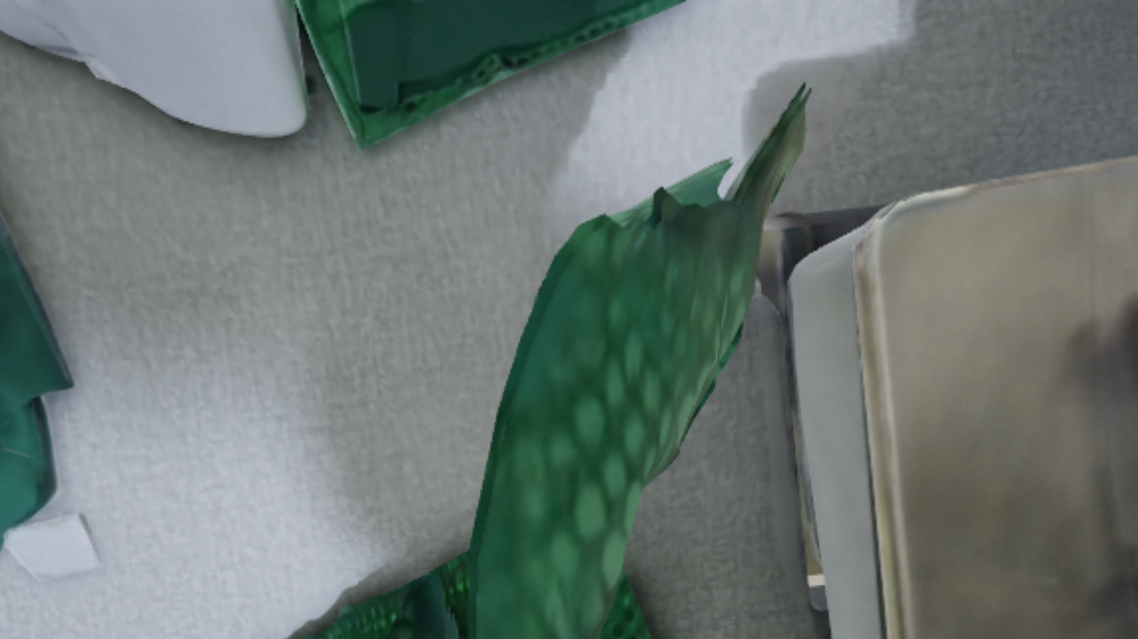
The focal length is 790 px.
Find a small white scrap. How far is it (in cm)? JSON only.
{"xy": [70, 554], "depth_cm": 38.1}
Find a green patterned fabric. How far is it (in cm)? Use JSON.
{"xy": [648, 315], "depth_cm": 10.7}
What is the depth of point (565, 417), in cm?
9.4
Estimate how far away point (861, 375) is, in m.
0.275
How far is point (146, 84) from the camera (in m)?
0.349
